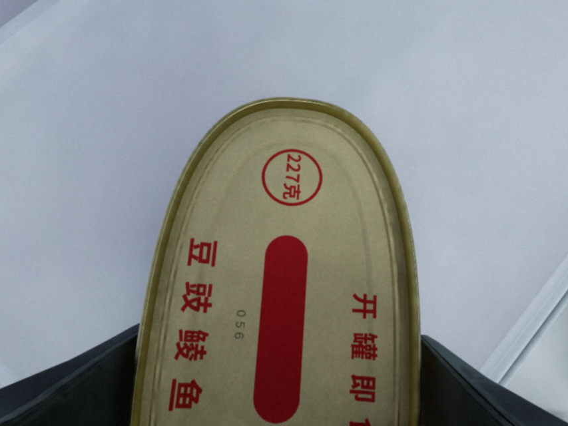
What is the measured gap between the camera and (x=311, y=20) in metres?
0.235

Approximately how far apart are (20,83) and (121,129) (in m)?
0.059

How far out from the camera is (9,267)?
198 mm

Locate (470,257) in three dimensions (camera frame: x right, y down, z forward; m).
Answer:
(0.091, 0.022, 0.200)

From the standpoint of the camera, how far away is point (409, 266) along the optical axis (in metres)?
0.115

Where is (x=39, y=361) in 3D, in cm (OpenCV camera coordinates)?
(-10.6, 6.5, 18.5)

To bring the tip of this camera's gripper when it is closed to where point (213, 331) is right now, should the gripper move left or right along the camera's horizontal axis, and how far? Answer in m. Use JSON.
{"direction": "left", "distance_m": 0.019}

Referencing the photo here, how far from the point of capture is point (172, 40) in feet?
0.758

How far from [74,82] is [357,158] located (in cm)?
17.4

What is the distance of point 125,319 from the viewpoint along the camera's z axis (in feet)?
0.632

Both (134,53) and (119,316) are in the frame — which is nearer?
(119,316)

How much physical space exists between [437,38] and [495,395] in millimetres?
203

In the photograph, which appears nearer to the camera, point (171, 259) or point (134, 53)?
point (171, 259)

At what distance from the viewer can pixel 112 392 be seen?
10.8 cm

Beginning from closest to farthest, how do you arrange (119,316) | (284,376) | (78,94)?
(284,376)
(119,316)
(78,94)

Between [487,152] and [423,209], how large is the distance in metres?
0.048

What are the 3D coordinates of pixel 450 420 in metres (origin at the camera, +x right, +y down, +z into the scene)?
(0.042, 0.052, 0.103)

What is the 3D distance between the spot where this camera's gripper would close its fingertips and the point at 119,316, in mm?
96

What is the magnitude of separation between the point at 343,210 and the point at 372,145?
0.87 inches

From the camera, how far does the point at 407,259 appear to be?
0.382ft

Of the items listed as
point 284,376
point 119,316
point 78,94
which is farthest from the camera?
point 78,94

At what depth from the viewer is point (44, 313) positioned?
192 mm

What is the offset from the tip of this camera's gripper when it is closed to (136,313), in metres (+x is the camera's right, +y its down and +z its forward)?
(-0.068, 0.010, 0.058)

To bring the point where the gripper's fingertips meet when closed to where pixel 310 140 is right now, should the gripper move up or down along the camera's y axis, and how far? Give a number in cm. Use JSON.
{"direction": "up", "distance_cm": 5.9}

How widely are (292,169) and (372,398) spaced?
67 mm

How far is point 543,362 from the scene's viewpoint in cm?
47.8

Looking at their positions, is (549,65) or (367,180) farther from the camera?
(549,65)
